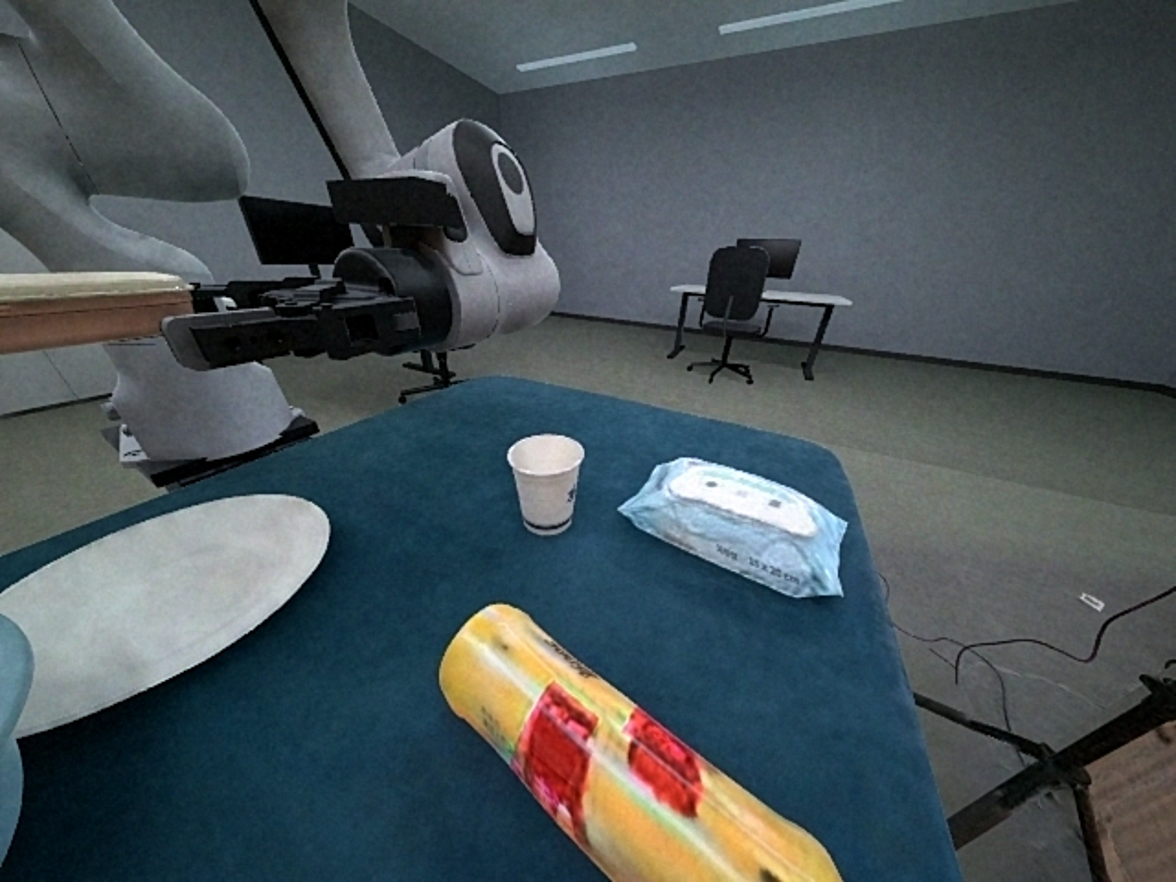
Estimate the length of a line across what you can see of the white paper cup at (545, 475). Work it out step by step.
Real span ≈ 10.2 cm
Endpoints: (545, 435), (545, 534)
Span in pixels = 534 - 435 = 99 px
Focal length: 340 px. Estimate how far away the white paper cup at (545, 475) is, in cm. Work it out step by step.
Distance from the camera = focal length * real span / span in pixels = 340 * 10.2 / 99 = 35.0 cm
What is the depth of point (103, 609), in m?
0.26
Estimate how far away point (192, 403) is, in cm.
40.4
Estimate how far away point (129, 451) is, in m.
0.42
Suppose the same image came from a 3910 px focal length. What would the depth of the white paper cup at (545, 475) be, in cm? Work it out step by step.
Distance from the camera = focal length * real span / span in pixels = 3910 * 10.2 / 99 = 402.8 cm
